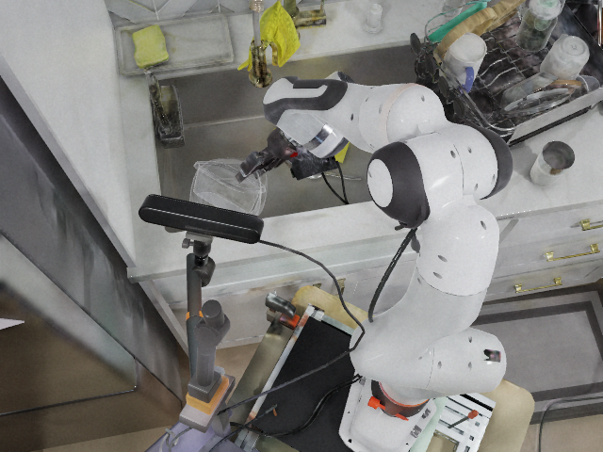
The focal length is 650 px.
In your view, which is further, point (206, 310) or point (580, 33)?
point (580, 33)

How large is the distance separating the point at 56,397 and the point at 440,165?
0.944 m

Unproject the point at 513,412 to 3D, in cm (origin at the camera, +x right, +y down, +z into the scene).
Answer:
(46.5, 41.1, 143.3)

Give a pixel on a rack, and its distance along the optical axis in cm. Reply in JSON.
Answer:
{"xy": [586, 25], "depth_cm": 146.9}

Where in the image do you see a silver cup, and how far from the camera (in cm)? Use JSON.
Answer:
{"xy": [557, 153], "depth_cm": 140.3}

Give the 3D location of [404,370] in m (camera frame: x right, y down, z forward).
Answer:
(0.163, 0.229, 1.031)

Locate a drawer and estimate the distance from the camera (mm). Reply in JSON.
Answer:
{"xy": [497, 284], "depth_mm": 1999}

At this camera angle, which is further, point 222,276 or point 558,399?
point 558,399

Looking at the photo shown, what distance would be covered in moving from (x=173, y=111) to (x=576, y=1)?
0.961 meters

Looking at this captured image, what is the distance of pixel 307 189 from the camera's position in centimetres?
168.8

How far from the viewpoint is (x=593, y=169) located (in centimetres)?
145.5

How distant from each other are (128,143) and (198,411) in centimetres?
71.8

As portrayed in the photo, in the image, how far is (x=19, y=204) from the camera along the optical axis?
2.794 feet

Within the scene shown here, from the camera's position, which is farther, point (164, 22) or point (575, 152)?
point (164, 22)

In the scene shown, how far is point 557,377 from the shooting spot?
2190mm

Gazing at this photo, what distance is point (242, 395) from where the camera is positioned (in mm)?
1405

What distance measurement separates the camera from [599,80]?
1429 millimetres

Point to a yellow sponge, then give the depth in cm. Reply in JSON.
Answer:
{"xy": [152, 38], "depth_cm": 153.5}

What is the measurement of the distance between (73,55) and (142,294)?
773 millimetres

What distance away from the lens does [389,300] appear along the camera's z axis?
1.964 m

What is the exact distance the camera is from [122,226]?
1.254 m
